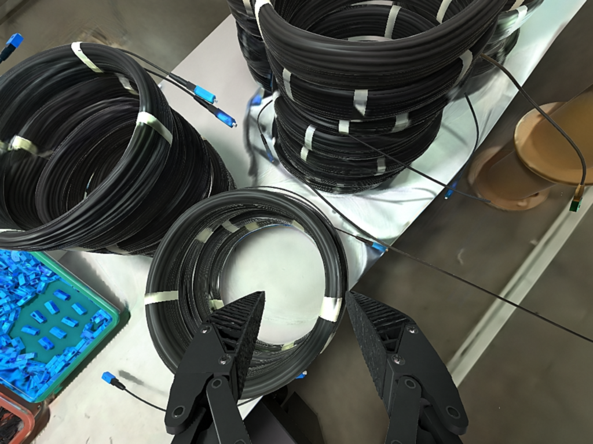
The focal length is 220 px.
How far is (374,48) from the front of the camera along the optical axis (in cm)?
18.4

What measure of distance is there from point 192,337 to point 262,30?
1.263 feet

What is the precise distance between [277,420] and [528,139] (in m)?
1.37

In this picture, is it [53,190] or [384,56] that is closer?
[384,56]

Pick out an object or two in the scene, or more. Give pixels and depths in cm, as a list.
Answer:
- green tray (13,378): 41.8 cm
- ring (165,325): 26.7 cm

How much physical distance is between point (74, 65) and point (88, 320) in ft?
1.53

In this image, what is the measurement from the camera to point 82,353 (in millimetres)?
425

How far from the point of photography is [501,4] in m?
0.18

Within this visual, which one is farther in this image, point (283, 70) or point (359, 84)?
point (283, 70)

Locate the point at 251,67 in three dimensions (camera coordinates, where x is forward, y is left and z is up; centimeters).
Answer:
(52.4, 10.8, 36.8)

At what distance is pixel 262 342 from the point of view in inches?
15.70

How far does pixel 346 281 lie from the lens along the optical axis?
0.29 m

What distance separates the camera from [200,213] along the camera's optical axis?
29.1 centimetres

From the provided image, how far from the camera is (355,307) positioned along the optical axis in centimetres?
14.6

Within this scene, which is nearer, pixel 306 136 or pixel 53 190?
pixel 306 136

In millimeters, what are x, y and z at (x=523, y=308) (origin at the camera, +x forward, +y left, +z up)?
(273, -281, -107)

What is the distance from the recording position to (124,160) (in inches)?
8.69

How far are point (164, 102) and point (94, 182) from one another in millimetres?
271
